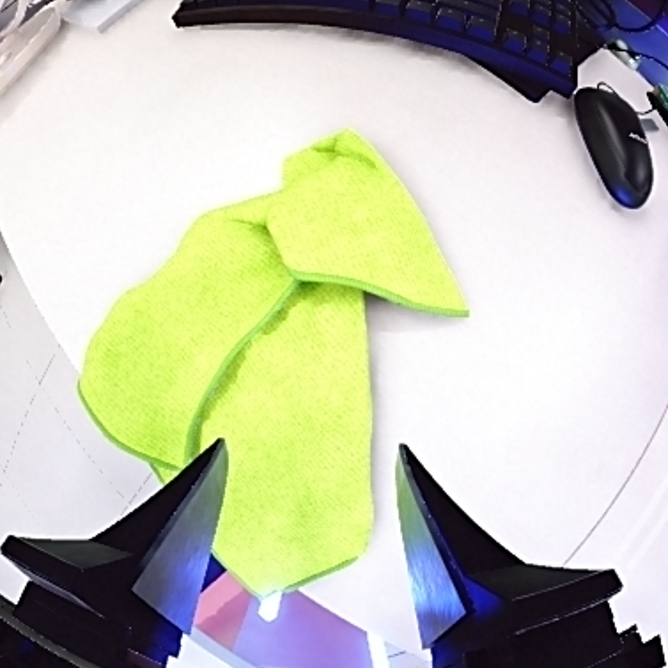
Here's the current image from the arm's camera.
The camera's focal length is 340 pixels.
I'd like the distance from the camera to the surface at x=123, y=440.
About 15.1 cm
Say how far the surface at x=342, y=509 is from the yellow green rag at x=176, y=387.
About 10.9 cm
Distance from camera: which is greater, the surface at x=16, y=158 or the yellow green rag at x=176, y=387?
The surface at x=16, y=158
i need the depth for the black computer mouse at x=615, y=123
About 14.7 cm
